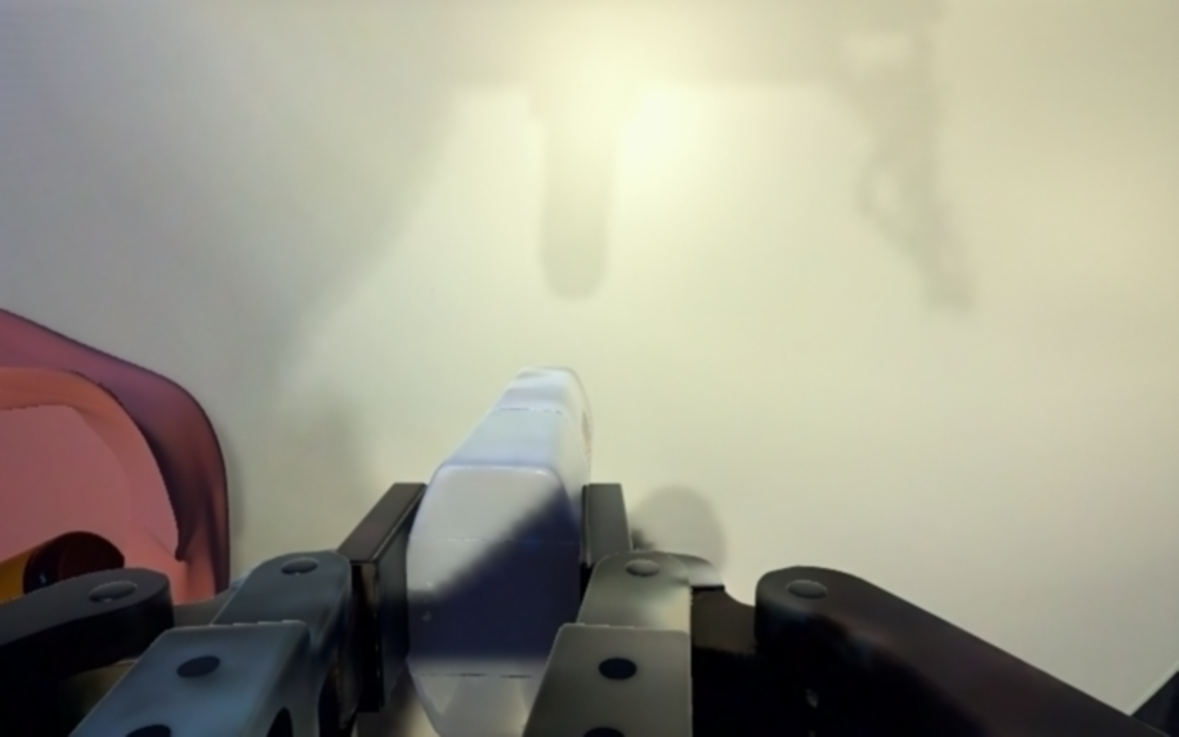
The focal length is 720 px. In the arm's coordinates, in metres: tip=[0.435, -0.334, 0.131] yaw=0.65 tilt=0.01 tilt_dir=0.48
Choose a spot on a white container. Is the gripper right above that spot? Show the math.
White container: pixel (556, 386)
Where the gripper would land: (539, 424)
Error right in the image ≈ 0.007 m
Error up in the image ≈ 0.020 m
Image right, in the arm's axes = (cos(yaw), sin(yaw)) = (cos(0.65), sin(0.65)) = (0.796, 0.605)
Image up, in the arm's axes = (-sin(yaw), cos(yaw)) = (-0.605, 0.796)
Move = error right * image right + error up * image up = 0.007 * (0.796, 0.605) + 0.020 * (-0.605, 0.796) = (-0.007, 0.020) m
Target = tip + move = (0.435, -0.334) + (-0.007, 0.020) = (0.428, -0.314) m
Length of the move = sqrt((-0.007)^2 + 0.020^2) = 0.021 m
Lined up (within 0.02 m)? 0.021 >= 0.02, so no
